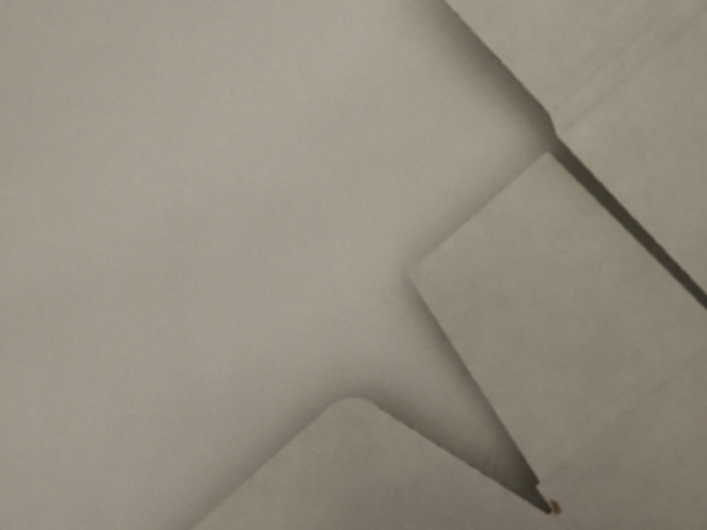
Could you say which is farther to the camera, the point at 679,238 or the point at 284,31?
the point at 284,31

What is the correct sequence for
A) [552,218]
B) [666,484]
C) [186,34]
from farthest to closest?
[186,34], [552,218], [666,484]

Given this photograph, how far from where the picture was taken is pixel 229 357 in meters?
0.192

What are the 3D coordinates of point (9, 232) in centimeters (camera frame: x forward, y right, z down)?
(23.5, -8.5, -0.8)

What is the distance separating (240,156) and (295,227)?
0.96 inches

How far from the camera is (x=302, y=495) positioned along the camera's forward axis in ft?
0.552

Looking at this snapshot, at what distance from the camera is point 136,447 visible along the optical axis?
196mm

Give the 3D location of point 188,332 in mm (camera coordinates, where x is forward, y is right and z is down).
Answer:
(199, -34, 14)

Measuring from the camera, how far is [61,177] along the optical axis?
232 mm

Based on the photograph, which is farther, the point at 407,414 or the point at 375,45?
the point at 375,45

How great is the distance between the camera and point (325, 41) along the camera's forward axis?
0.674ft

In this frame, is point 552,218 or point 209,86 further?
point 209,86

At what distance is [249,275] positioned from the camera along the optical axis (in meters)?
0.196

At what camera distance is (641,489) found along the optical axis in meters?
0.142

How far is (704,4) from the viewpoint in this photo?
0.156 m

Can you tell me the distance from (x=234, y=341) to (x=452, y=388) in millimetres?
49

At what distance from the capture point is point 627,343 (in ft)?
0.491

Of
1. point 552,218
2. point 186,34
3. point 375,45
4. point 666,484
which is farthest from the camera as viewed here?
point 186,34

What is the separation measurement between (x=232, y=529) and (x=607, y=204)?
88 mm

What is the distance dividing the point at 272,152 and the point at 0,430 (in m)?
0.088

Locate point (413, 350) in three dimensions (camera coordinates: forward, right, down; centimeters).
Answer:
(17.3, 1.1, 1.6)

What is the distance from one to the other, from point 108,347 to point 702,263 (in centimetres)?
12.5

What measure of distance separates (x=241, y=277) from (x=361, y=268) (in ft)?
0.092
